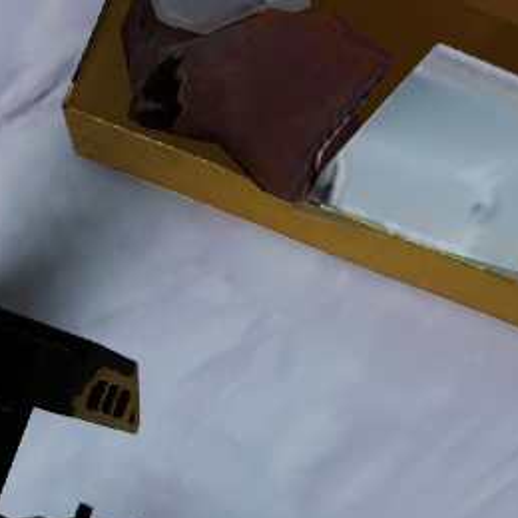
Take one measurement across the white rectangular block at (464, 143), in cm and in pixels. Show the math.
Actual size ≈ 12.6 cm
Edge pixels: (422, 244), (498, 65)
Size in the image = √((498 - 422)² + (244 - 65)²) = 194 px
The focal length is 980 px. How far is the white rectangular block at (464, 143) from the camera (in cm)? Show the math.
Distance from the camera = focal length × actual size / size in the image = 980 × 12.6 / 194 = 63.6 cm
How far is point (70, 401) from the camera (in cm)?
31.1
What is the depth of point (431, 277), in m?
0.652
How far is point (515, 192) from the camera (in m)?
0.622
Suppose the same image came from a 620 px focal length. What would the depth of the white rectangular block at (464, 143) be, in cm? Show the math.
Distance from the camera = focal length × actual size / size in the image = 620 × 12.6 / 194 = 40.3 cm
